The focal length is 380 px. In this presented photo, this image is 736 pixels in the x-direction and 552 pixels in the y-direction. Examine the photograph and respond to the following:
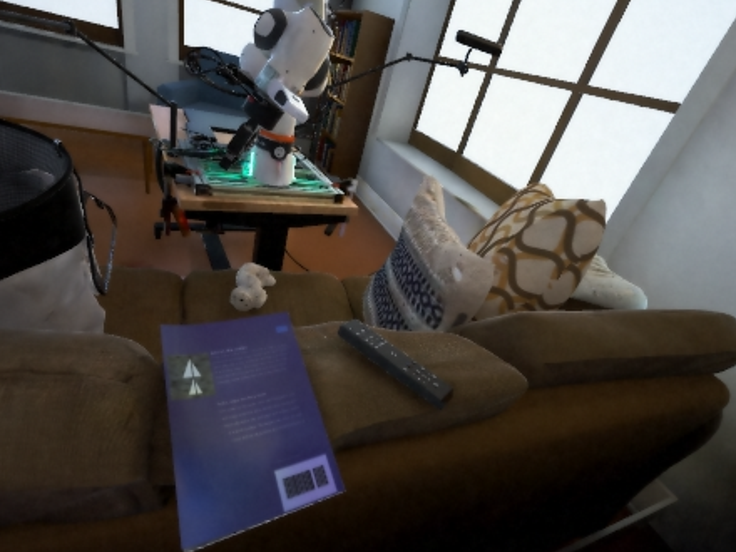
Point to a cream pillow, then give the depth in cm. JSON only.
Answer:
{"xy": [429, 248], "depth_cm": 97.0}

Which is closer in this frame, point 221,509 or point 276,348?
point 221,509

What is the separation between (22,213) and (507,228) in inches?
40.89

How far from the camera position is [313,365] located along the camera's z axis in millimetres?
494

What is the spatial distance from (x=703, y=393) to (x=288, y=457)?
0.955 m

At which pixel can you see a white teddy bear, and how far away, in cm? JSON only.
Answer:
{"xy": [253, 283], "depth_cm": 112.4}

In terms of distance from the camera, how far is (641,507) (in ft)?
4.684

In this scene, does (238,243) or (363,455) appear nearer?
(363,455)

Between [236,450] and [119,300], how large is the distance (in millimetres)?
843

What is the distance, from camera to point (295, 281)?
1301 mm

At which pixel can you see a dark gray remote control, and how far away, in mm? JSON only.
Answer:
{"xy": [415, 372], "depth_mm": 509}

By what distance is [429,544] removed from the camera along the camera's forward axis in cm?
73.2

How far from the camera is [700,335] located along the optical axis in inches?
32.00

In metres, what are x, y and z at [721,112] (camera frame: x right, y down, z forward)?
(1.145, -0.528, 1.271)

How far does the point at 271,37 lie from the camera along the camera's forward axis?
0.743 metres

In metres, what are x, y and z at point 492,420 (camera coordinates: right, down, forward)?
(0.200, 0.235, 0.611)

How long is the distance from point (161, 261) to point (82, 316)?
1454 mm

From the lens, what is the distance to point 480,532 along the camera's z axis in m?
0.807

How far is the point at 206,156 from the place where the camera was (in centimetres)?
125.9

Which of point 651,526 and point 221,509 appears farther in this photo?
point 651,526
